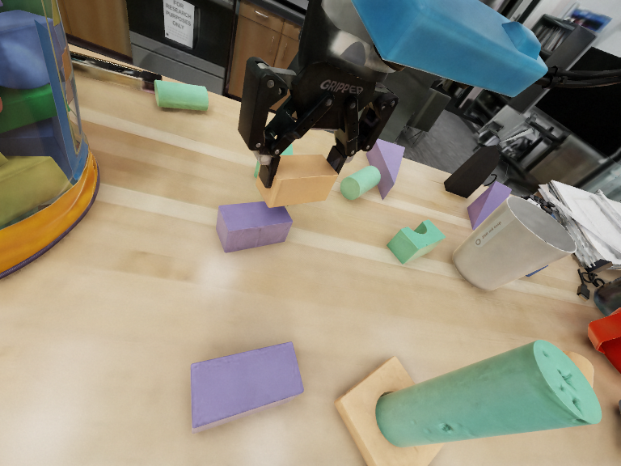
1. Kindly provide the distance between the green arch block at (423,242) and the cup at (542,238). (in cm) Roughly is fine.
The segment joining the green arch block at (423,242) and the cup at (542,238) has a length of 18 cm.
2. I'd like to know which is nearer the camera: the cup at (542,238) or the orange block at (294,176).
Out of the cup at (542,238) and the orange block at (294,176), closest to the camera is the orange block.
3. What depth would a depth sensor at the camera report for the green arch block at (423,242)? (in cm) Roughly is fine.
From the look of it, the green arch block at (423,242) is 36 cm from the camera.
